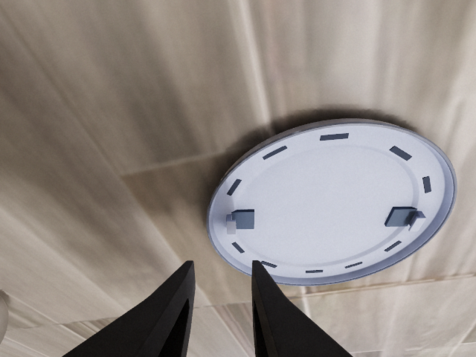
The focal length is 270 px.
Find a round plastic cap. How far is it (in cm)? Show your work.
Pixel: (387, 202)
Edge pixels: (206, 227), (456, 176)
Size in pixels = sqrt((456 - 206)^2 + (227 - 176)^2) = 255 px
Actual size ≈ 11.1 cm
Distance from the camera = focal length * actual size / size in pixels = 270 * 11.1 / 255 = 11.8 cm
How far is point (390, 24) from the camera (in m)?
0.082
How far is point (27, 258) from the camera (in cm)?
16.3
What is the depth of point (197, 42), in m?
0.085
